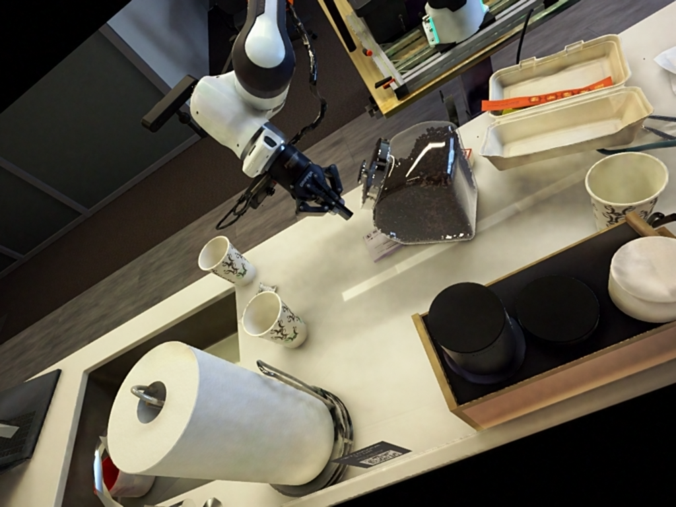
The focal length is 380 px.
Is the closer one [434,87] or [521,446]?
[521,446]

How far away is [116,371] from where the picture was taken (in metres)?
1.124

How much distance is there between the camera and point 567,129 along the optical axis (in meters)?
0.688

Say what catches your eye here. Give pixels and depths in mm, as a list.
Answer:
- takeout container [504, 146]: 745 mm
- black round cap [562, 297]: 376 mm
- metal paper towel holder [300, 491]: 580 mm
- white paper towel roll [204, 392]: 397 mm
- coffee jar [432, 184]: 576 mm

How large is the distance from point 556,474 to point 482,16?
1.385 m

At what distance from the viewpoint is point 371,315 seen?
717 millimetres

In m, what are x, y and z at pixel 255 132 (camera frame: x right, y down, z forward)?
(-0.144, -0.212, 0.664)

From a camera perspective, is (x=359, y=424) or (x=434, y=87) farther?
(x=434, y=87)

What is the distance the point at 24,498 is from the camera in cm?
93.0

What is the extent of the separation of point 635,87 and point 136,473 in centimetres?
87.7

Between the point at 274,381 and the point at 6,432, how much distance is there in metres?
0.546

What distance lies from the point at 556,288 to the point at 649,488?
110.5 cm

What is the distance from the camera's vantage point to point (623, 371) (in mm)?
425

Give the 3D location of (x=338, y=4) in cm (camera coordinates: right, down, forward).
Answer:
(0.4, -111.4, 170.1)

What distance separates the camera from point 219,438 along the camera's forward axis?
1.343ft

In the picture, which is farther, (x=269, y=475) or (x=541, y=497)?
(x=541, y=497)

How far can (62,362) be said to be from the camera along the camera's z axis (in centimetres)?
115.3

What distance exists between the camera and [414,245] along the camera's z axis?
2.460 feet
